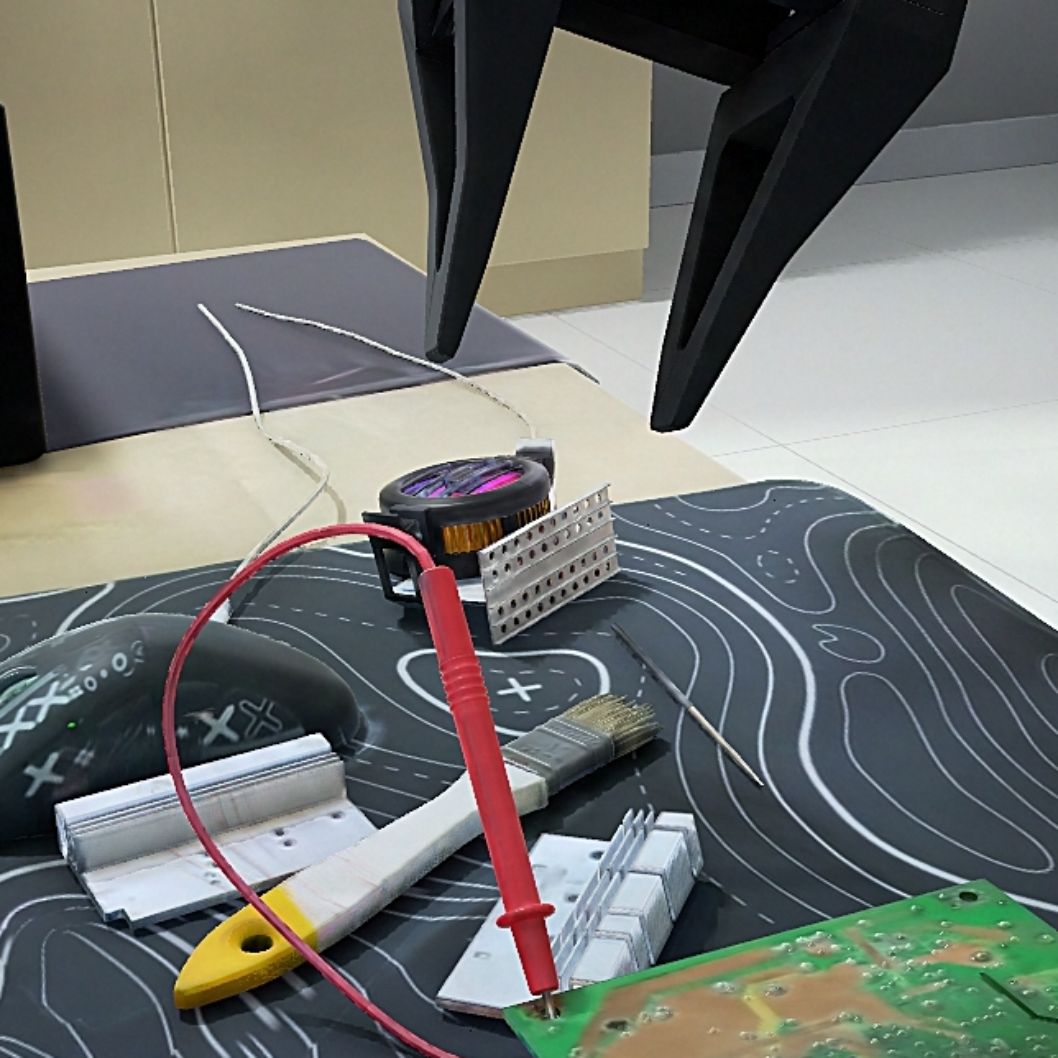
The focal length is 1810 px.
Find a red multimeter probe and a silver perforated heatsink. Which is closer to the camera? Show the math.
Red multimeter probe: pixel (503, 833), depth ≈ 34.9 cm
Silver perforated heatsink: pixel (582, 541), depth ≈ 62.3 cm
Depths: 34.9 < 62.3
Closer: red multimeter probe
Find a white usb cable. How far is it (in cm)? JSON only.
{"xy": [257, 549], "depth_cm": 64.8}
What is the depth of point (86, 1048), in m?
0.406
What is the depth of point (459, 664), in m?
0.360
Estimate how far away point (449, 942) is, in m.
0.439
